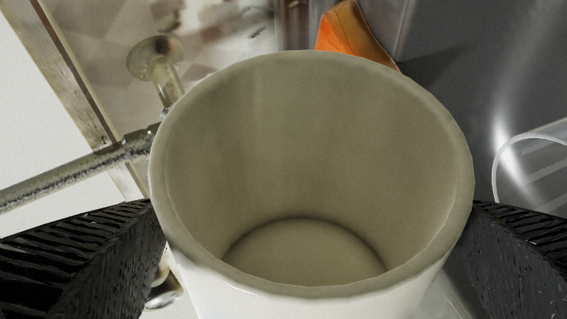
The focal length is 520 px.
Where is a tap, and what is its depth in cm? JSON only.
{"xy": [121, 153], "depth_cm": 34.7}
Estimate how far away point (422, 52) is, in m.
0.361
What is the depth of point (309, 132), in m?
0.171
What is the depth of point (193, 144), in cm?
14.5
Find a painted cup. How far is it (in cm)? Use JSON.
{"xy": [290, 223], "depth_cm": 20.5}
